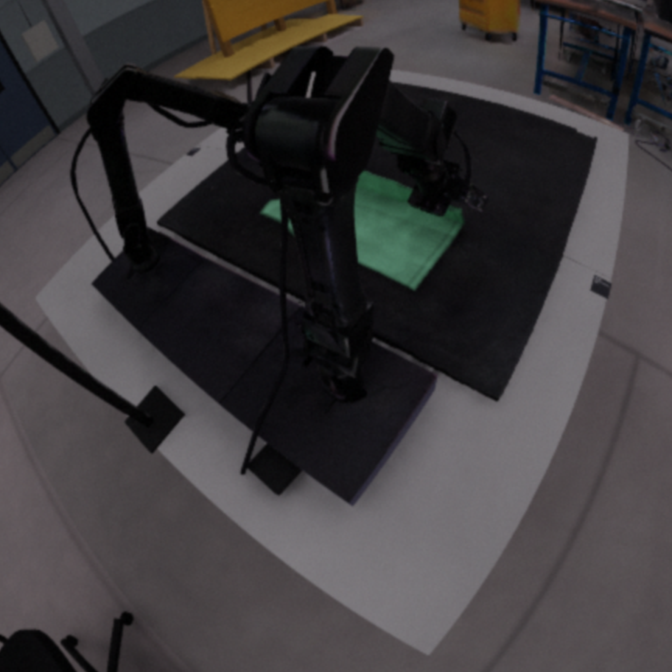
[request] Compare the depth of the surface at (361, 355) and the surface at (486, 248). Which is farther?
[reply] The surface at (486, 248), it's more distant.
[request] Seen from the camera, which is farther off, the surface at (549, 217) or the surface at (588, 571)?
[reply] the surface at (588, 571)
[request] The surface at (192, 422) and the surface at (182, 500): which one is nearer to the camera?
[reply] The surface at (192, 422) is the nearer one.
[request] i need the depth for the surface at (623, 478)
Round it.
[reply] Depth: 105 cm.
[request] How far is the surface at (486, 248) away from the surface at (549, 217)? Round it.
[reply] It comes to 20 cm.
